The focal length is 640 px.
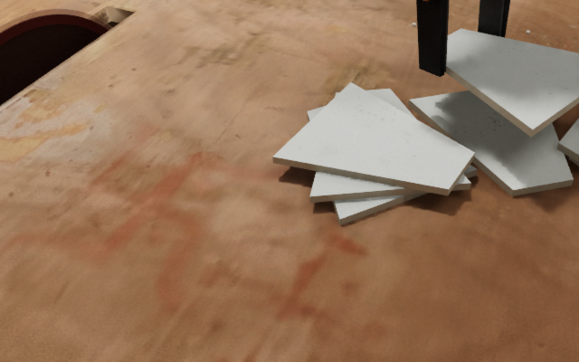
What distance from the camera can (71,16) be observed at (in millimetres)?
617

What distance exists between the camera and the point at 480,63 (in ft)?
1.553

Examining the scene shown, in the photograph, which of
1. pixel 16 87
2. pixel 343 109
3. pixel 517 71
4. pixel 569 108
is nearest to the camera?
pixel 569 108

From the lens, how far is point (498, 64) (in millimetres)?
470

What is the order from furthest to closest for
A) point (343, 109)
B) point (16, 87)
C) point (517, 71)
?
point (16, 87) → point (343, 109) → point (517, 71)

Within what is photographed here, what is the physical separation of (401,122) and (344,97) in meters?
0.054

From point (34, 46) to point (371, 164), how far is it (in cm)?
34.1

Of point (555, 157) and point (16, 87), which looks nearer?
point (555, 157)

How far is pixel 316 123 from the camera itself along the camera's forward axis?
0.487 meters

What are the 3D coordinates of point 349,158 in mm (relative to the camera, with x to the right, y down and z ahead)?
(42, -16, 455)

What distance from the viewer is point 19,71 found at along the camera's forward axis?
584mm

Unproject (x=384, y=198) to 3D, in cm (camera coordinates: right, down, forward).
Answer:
(6.5, 1.2, 44.1)

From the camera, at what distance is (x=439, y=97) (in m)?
0.526

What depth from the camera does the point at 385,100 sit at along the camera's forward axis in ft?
1.689

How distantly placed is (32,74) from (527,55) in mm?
432

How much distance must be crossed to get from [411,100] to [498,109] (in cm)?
10.2

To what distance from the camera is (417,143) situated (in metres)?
0.464

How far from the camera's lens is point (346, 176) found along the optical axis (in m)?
0.450

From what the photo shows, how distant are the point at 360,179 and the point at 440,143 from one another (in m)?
0.066

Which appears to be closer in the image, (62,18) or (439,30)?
(439,30)

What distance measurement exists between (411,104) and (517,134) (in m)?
0.087

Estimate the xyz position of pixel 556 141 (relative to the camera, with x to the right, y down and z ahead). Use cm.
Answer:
(19.8, -2.9, 47.7)

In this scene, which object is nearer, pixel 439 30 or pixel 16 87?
pixel 439 30
